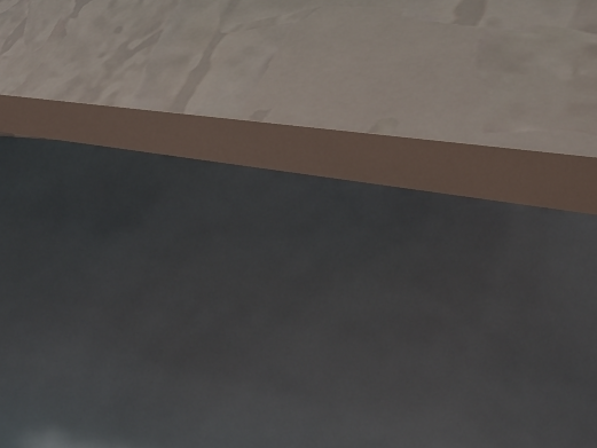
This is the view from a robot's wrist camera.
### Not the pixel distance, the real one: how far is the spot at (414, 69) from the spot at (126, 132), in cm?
13.5

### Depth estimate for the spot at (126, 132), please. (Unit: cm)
42.9

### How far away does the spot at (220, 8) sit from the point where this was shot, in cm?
42.8

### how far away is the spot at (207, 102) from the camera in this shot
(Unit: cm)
39.3

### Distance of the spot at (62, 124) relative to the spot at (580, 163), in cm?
23.9

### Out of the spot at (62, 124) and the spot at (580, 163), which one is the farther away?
spot at (62, 124)

